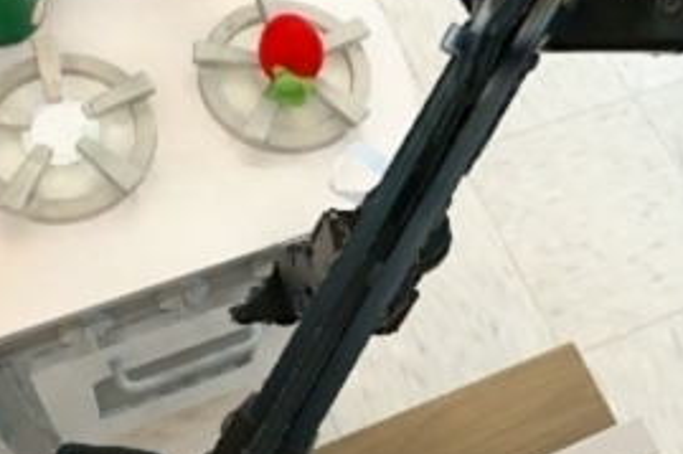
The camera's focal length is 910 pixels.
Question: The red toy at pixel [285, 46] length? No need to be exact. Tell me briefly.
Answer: About 7 centimeters.

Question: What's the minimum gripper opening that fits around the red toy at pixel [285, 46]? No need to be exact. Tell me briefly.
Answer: I'd put it at 5 centimeters.

